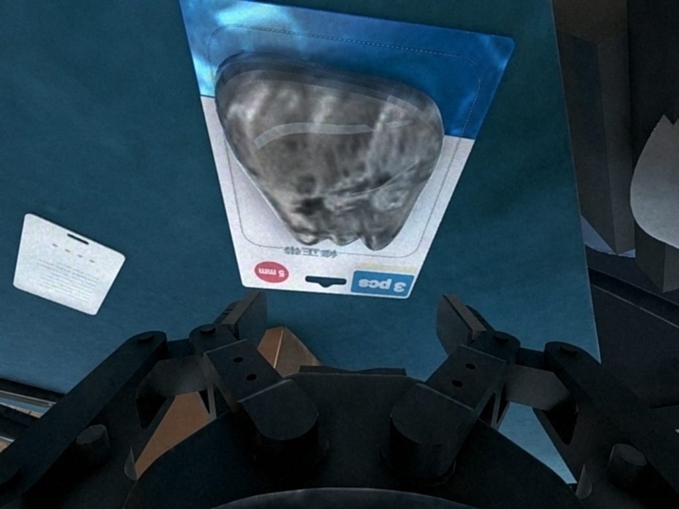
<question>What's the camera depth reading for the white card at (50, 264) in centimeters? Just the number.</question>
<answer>21.4</answer>
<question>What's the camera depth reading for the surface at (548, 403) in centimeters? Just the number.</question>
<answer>9.6</answer>
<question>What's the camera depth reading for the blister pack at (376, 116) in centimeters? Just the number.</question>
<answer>11.7</answer>
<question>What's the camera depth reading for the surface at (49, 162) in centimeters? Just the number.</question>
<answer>16.0</answer>
